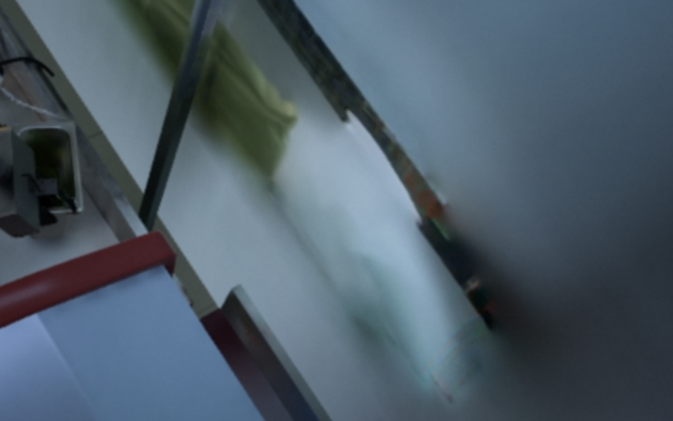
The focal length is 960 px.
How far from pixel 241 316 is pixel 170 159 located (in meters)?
0.70

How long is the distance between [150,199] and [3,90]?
2.533ft

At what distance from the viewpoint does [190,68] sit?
1955mm

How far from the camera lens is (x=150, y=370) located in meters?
1.23

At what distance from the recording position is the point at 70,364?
116.8 centimetres

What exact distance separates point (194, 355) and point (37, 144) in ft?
1.98

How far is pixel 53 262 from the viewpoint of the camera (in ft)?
5.59

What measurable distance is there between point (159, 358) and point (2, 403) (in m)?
0.21

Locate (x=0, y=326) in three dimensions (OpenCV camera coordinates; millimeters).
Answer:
(-404, 139, 1147)

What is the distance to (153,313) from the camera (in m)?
1.28

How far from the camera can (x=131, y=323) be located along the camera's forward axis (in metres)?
1.25

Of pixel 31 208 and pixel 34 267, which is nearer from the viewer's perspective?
pixel 31 208

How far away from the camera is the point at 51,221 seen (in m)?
1.58

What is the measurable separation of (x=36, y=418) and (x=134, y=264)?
0.838 feet

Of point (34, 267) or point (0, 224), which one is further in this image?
point (34, 267)

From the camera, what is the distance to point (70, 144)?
5.406 feet

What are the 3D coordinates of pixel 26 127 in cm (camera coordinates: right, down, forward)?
(-52.8, -14.2, 163.7)

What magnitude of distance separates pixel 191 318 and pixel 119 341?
0.388ft

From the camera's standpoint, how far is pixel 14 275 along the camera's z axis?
5.491 feet

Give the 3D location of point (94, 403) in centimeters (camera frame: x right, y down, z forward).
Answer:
(-29.4, 23.4, 115.7)
